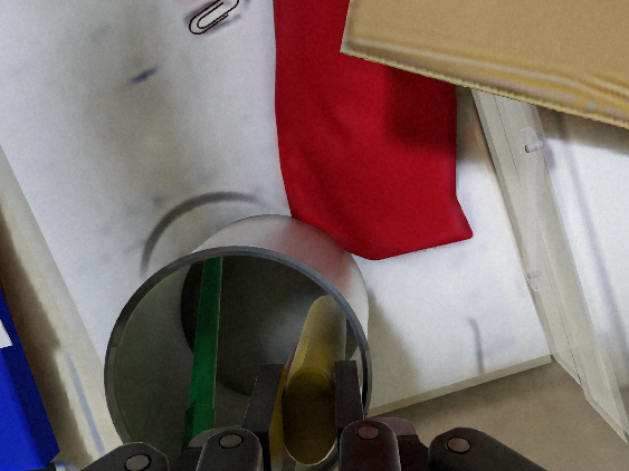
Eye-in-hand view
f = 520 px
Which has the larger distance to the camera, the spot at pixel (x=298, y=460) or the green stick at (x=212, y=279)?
The green stick at (x=212, y=279).
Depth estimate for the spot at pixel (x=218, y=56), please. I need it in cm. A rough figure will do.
24 centimeters.
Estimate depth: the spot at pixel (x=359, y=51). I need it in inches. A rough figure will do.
6 inches.
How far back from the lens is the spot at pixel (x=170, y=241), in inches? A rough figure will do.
10 inches.
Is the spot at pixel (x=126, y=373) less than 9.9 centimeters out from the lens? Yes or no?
No.
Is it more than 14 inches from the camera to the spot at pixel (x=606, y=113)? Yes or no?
No.
